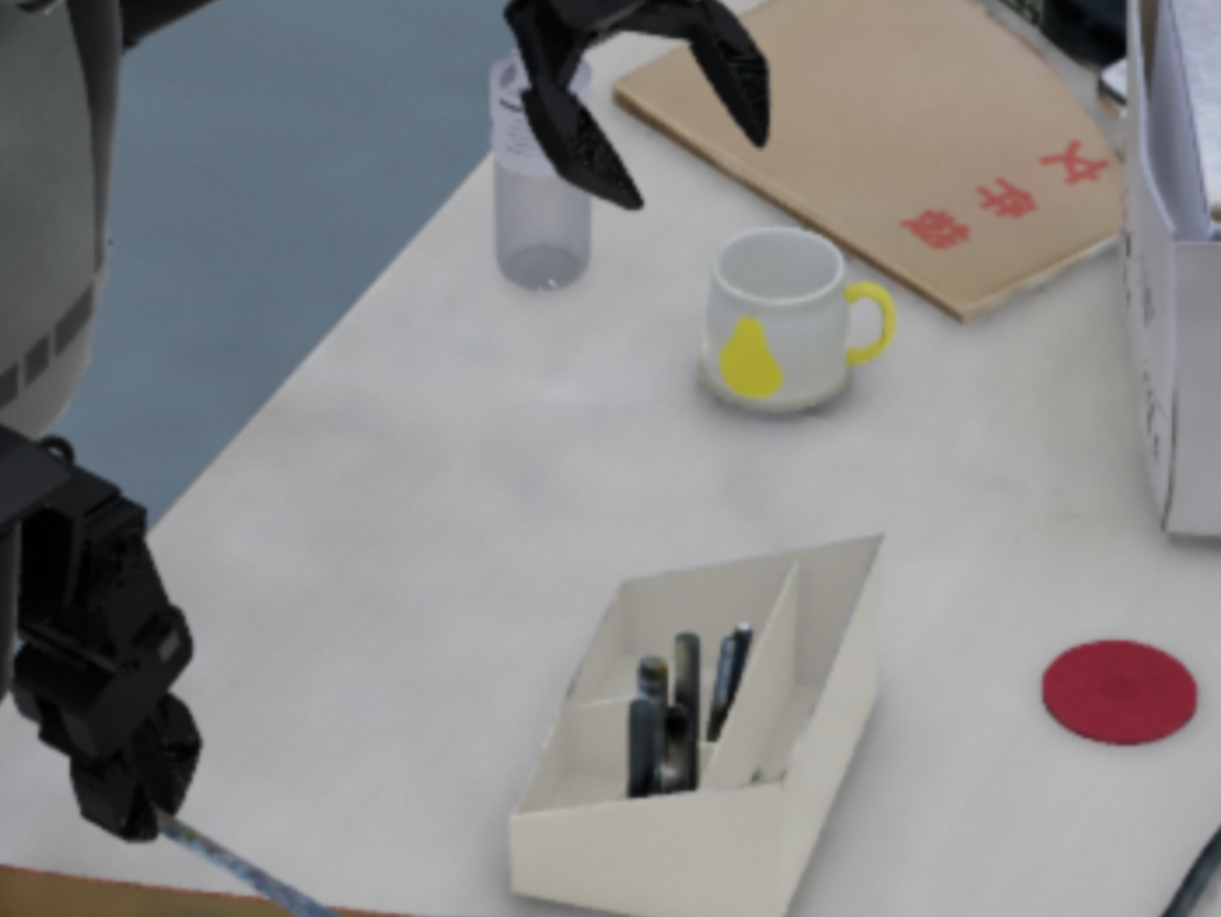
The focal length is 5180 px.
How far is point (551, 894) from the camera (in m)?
2.942
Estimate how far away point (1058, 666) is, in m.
3.080
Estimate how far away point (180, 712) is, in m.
2.663
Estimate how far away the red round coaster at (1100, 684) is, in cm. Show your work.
Physical size ≈ 8.9 cm
Edges: (1043, 693), (1196, 693)
Apparent size = 1196 - 1043 = 153 px
Depth = focal length × physical size / apparent size = 5180 × 8.9 / 153 = 301.3 cm
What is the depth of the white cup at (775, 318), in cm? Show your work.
Physical size ≈ 12.1 cm
Edges: (703, 318), (895, 318)
Apparent size = 895 - 703 = 192 px
Depth = focal length × physical size / apparent size = 5180 × 12.1 / 192 = 326.4 cm
